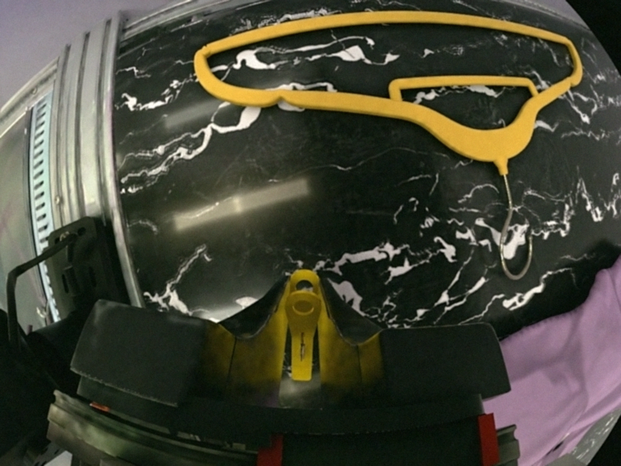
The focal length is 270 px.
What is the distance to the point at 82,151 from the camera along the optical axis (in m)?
0.170

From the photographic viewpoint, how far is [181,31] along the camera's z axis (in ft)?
0.548

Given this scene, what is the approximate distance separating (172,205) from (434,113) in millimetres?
193

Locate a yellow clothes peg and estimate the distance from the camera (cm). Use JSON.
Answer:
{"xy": [304, 316], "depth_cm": 12.5}

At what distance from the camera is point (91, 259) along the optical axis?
0.512 feet

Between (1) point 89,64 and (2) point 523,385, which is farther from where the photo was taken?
(1) point 89,64

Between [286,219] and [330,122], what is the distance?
0.234ft

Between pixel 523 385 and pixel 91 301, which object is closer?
pixel 523 385

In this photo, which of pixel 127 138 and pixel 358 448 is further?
pixel 127 138

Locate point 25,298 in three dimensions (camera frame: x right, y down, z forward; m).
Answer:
(-0.311, 0.072, 0.174)

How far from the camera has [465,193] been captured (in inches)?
6.87

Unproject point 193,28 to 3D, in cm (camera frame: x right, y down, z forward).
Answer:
(-9.7, -16.9, 16.7)

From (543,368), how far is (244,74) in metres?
0.317

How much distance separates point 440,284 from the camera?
17.8cm

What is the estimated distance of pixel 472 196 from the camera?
0.573ft

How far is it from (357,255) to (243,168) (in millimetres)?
94

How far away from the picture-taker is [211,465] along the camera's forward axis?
0.086 feet

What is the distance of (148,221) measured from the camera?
0.175 m

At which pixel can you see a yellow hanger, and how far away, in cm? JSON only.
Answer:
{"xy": [453, 135], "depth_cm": 16.3}
